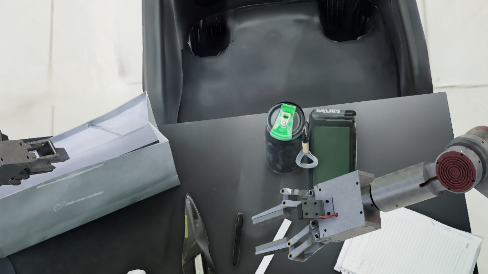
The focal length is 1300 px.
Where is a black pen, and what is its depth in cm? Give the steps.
Location: (239, 220)
Endpoints: (234, 266), (240, 212)
Size in the image = sqrt((240 - 234)^2 + (266 - 212)^2) = 54 px
True size: about 9.7 cm
Distance = focal length * true size / size in the image = 1300 * 9.7 / 54 = 233.5 cm
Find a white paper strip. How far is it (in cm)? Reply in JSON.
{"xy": [282, 233], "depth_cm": 229.0}
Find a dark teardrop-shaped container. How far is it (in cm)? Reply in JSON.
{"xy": [196, 237], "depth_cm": 228.6}
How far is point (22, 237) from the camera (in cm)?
225.0
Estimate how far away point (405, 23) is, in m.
2.573
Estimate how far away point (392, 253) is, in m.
2.248
